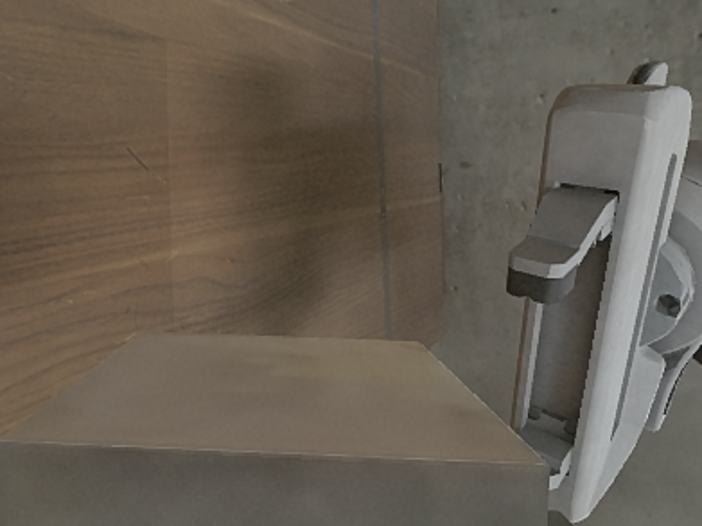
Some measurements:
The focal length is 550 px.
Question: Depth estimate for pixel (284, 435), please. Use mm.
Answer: Pixel (284, 435) sits about 57 millimeters away.

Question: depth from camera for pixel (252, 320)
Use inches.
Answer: Close to 17.2 inches.

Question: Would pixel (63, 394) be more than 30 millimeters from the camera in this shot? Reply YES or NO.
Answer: YES

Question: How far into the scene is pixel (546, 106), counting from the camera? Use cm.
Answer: About 79.1 centimeters from the camera.

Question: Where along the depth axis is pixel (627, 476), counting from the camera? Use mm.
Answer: Pixel (627, 476) sits about 826 millimeters away.

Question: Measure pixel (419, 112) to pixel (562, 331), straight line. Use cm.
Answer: My estimate is 57.2 centimeters.

